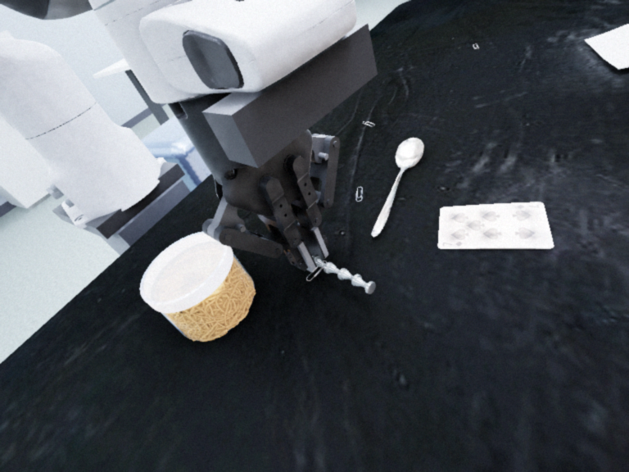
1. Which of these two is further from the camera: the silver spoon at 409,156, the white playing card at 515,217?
silver spoon
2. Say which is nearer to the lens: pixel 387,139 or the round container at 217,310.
round container at 217,310
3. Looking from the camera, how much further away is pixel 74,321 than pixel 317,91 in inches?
9.3
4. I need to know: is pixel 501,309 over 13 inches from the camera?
No.
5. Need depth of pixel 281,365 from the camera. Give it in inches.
10.4
